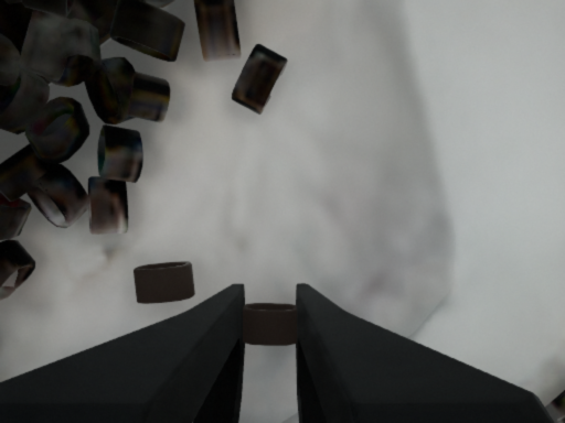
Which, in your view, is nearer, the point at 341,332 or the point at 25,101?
the point at 341,332

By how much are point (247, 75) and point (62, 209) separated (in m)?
0.05

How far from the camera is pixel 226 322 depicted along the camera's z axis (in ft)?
0.29

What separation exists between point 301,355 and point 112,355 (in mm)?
56

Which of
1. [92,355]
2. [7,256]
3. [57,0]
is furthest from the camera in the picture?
[7,256]

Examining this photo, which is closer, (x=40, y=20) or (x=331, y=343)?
(x=331, y=343)

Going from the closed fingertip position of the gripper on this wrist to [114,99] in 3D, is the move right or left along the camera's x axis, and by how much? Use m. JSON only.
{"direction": "left", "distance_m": 0.036}

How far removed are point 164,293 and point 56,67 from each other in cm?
5.4

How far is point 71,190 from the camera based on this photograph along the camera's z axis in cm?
11.7

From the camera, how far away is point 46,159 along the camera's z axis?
11.1 centimetres

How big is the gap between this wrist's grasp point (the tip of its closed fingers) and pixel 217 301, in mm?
29

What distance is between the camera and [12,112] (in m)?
0.10

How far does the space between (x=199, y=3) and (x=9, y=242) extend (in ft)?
0.23

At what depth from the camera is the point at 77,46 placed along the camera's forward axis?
0.329 feet

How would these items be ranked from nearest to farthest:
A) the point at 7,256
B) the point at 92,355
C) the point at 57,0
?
the point at 92,355 < the point at 57,0 < the point at 7,256

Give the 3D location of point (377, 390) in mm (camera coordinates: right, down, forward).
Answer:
(9, 18, 50)

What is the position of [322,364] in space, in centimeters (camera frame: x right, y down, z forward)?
(0.5, 2.0, 6.7)

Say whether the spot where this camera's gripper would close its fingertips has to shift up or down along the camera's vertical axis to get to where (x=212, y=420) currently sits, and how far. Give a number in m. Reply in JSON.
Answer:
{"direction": "down", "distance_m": 0.018}

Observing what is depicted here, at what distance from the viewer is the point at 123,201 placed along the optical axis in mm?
117

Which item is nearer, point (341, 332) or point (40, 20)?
point (341, 332)

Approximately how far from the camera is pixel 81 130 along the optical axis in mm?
114

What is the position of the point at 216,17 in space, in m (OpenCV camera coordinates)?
(-0.015, -0.043, 0.111)

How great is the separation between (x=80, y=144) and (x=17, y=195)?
0.02 m

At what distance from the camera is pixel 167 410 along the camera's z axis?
0.05m

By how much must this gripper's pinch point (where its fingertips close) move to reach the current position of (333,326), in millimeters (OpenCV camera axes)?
(11, -6, -47)

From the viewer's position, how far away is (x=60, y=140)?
0.356ft

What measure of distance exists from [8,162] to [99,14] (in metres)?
0.04
